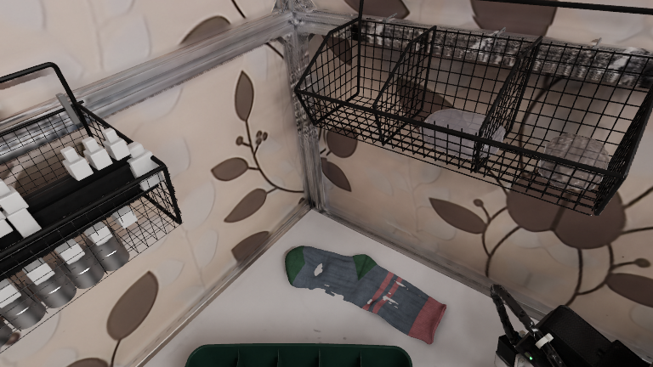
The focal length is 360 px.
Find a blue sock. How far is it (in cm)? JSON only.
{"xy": [416, 312], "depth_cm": 61.7}
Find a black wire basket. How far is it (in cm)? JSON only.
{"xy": [630, 145], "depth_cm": 30.9}
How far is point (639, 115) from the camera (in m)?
0.326
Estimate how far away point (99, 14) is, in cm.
40.3
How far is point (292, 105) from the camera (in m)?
0.727
